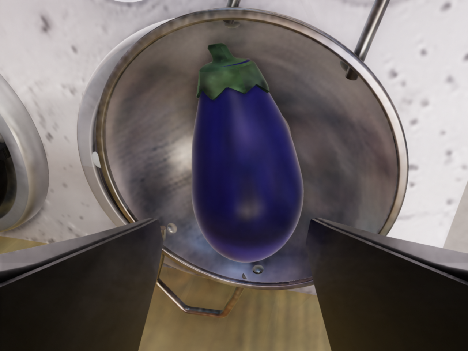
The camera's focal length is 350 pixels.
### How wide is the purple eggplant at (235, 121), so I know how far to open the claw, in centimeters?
3.3

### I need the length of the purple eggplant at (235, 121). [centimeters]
6.4

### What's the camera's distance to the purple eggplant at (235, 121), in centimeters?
10.0

